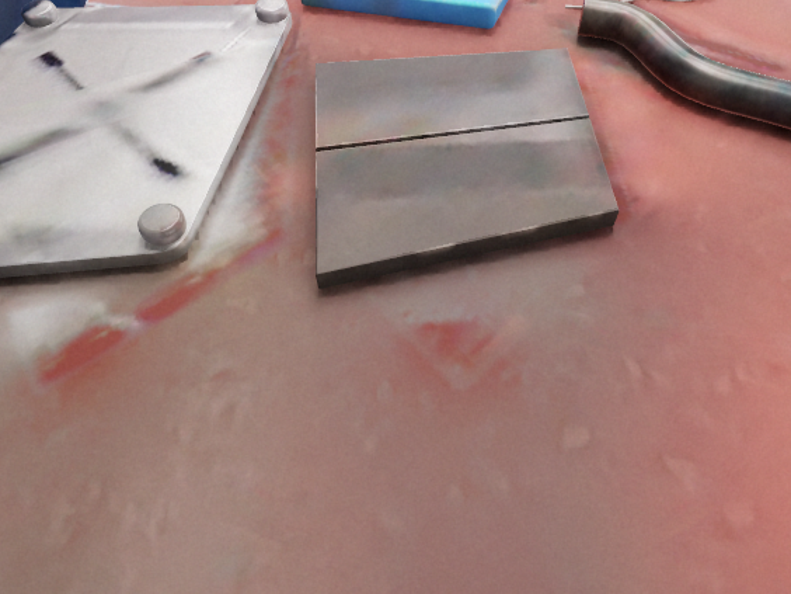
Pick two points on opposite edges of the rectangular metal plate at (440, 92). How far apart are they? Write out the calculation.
Physical span ≈ 14.9 cm
Endpoints: (315, 107), (576, 76)
Apparent span = sqrt((576 - 315)^2 + (107 - 76)^2) = 263 px
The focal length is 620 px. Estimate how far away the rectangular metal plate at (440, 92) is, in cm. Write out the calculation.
Distance from the camera = focal length * physical span / apparent span = 620 * 14.9 / 263 = 35.1 cm
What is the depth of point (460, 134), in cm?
33.2
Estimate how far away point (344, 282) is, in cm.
28.5
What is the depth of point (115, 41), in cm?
40.0
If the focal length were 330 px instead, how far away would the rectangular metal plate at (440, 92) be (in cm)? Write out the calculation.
Distance from the camera = focal length * physical span / apparent span = 330 * 14.9 / 263 = 18.7 cm
